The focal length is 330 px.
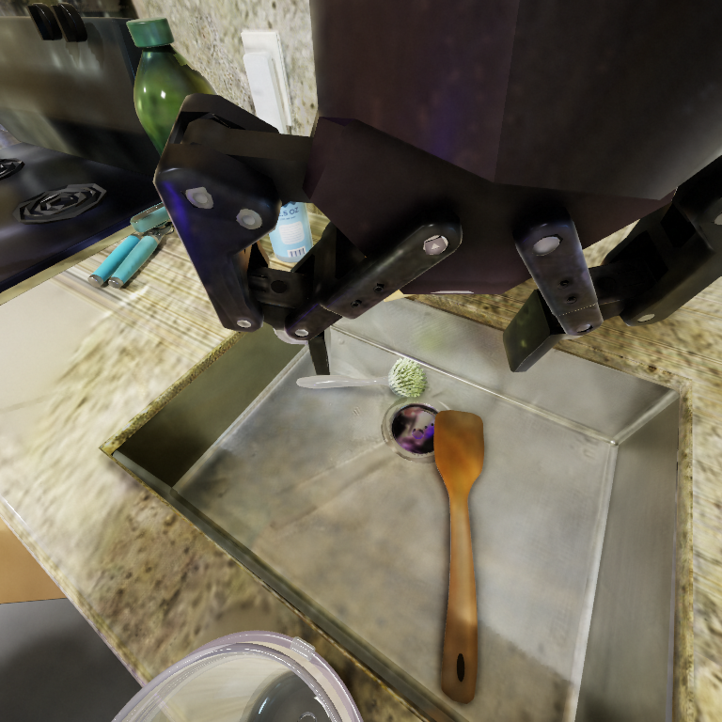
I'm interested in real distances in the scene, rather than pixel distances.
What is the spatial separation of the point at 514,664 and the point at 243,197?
0.480 m

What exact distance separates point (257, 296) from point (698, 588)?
37.9 centimetres

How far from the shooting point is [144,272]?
0.557 metres

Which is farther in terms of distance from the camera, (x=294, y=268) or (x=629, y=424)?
(x=629, y=424)

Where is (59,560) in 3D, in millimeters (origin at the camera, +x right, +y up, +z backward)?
(-261, -173, -287)

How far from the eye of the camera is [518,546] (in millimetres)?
411

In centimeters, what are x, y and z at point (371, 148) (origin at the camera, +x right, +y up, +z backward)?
(0.2, 3.9, -6.1)

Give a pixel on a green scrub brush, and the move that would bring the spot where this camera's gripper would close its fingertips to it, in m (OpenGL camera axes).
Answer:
(397, 375), offset (0.032, -0.021, -0.371)

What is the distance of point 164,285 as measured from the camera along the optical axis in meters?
0.531

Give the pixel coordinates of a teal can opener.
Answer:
(133, 257)

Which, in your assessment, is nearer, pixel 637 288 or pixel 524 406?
pixel 637 288

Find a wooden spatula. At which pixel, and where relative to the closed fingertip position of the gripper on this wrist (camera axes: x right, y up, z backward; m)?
[468,453], offset (0.129, -0.131, -0.308)

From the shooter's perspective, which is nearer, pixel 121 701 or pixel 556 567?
pixel 121 701

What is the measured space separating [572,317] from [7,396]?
58.5 cm

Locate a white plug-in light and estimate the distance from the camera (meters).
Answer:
(257, 76), 0.489 meters

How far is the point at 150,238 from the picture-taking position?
0.582 metres

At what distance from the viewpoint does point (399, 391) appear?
1.806ft

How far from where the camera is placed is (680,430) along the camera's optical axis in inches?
13.76

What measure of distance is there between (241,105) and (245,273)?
66.2 cm

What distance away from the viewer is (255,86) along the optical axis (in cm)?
49.9

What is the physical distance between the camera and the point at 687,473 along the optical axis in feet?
1.017
